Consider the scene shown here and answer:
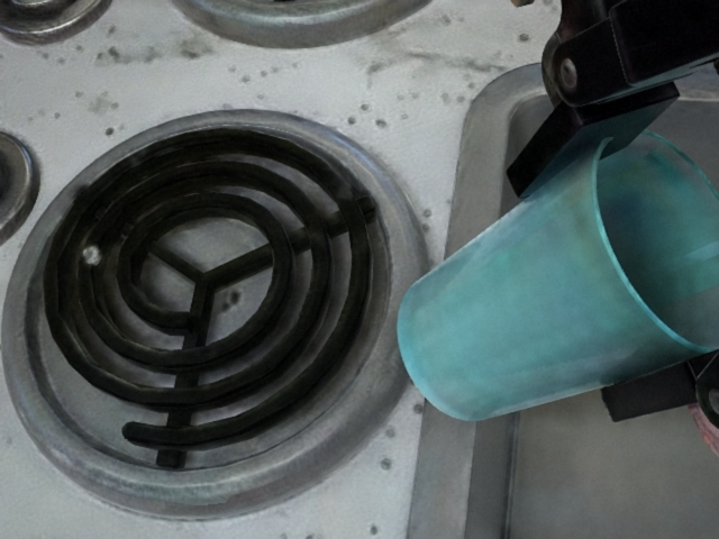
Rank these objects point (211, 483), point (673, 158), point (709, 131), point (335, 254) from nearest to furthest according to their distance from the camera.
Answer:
point (673, 158), point (211, 483), point (335, 254), point (709, 131)

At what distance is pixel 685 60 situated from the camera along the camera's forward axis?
102mm

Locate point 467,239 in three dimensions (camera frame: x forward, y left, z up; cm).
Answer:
(25.4, -3.3, 0.9)

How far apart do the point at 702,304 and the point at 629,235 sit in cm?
2.3

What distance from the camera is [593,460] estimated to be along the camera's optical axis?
0.934 ft

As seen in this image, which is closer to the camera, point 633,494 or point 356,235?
point 356,235

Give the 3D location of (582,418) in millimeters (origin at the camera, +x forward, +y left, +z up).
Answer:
(292, -78, -52)

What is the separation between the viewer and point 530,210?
16.5cm

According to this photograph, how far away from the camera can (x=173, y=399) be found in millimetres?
227

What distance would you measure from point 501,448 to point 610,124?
151mm

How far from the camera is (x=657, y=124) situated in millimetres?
275

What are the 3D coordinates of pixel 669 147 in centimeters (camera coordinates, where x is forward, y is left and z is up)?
(17.2, -6.4, 2.5)

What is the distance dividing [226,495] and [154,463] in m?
0.025

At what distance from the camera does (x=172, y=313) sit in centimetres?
23.8

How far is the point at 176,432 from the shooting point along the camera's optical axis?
222 millimetres

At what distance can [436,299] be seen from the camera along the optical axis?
7.29 inches

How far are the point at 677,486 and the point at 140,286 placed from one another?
0.613 ft

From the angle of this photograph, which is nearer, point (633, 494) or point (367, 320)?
point (367, 320)

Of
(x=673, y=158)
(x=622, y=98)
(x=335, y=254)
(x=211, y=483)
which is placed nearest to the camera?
(x=622, y=98)

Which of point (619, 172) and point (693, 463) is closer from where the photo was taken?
point (619, 172)

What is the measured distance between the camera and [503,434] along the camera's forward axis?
0.278 m

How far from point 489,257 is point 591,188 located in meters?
0.030

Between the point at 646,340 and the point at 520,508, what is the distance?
0.150 metres
